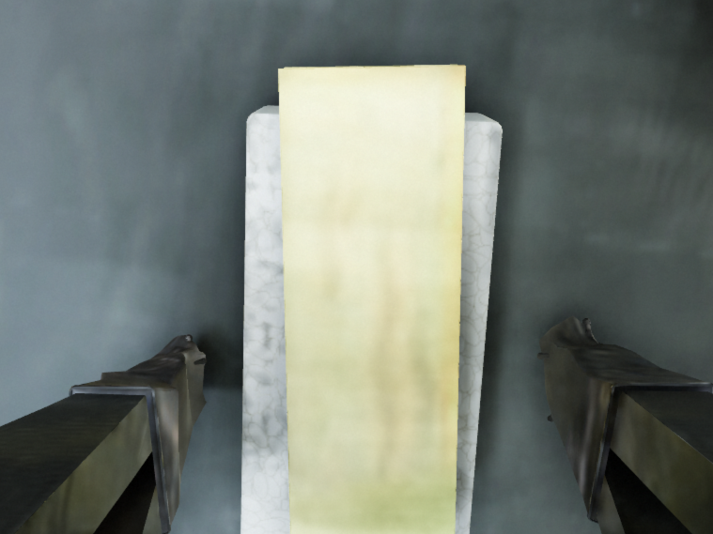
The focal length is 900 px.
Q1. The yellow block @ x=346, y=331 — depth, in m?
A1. 0.128 meters

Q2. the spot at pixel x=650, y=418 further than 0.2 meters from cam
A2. no

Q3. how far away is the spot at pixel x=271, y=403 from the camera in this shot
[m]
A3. 0.142 meters

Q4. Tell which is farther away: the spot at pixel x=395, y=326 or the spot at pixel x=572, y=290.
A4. the spot at pixel x=572, y=290

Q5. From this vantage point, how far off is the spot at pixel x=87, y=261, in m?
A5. 0.156 meters

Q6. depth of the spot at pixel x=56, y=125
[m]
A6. 0.151 meters

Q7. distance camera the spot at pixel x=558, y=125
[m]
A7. 0.151 meters

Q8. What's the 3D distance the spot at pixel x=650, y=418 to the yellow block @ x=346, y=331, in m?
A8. 0.042 meters

